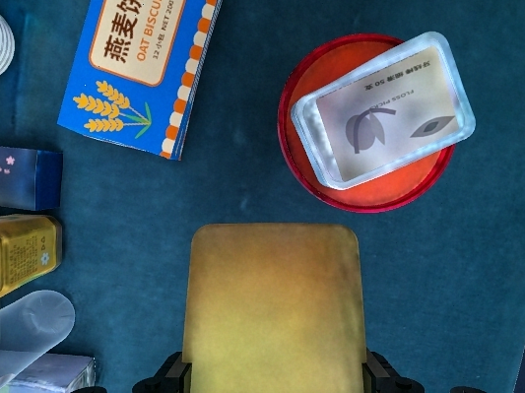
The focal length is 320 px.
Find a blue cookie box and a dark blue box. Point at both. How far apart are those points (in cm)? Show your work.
Blue cookie box: at (147, 62), depth: about 26.2 cm
Dark blue box: at (34, 185), depth: about 27.8 cm
Difference across the image: about 14.6 cm
Depth difference = 27.8 - 26.2 = 1.6 cm
Straight-line distance = sqrt(difference across the image^2 + depth difference^2) = sqrt(14.6^2 + 1.6^2) = 14.7 cm
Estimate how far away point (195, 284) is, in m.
0.126
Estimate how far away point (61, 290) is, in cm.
32.2
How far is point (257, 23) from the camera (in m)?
0.310
